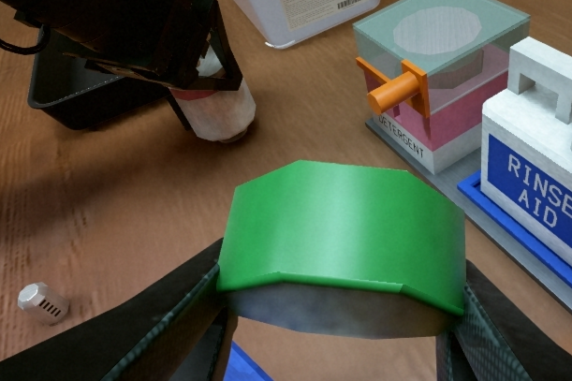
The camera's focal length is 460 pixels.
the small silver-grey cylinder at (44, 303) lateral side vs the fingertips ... Left
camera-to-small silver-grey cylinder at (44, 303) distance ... 13 inches
